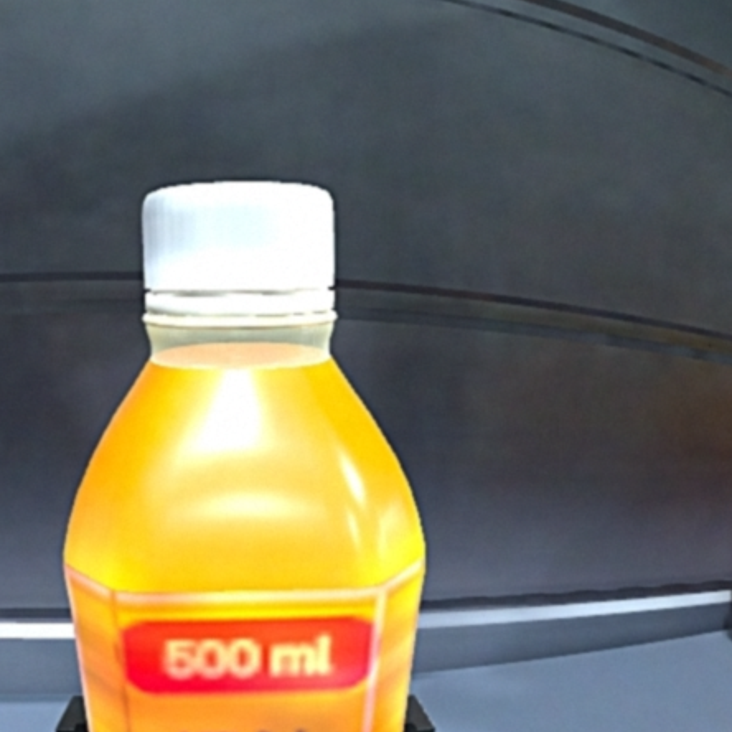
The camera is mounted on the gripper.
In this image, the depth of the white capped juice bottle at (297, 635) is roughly 3.9 inches.
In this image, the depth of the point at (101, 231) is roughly 10.4 inches.
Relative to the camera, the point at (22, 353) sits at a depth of 10.3 inches.
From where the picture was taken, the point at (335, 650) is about 3.9 inches away.
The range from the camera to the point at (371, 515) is 4.0 inches.
